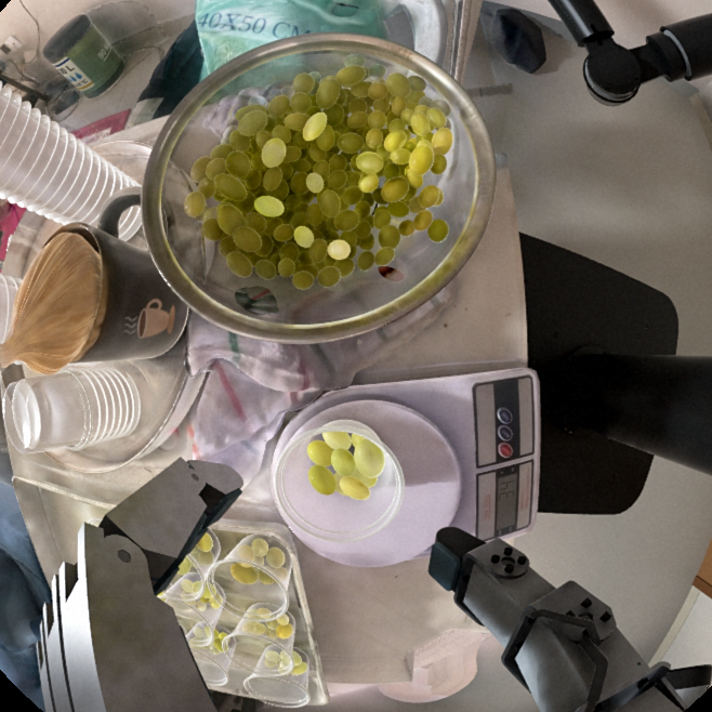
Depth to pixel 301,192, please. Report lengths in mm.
259 millimeters or so.
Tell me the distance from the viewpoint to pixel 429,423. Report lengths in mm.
Close to 242 millimeters.
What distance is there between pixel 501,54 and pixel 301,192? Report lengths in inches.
I get 59.5 inches.
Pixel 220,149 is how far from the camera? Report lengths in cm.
I'd estimate 22.7 centimeters.
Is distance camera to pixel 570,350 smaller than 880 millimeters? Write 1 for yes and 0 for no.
1
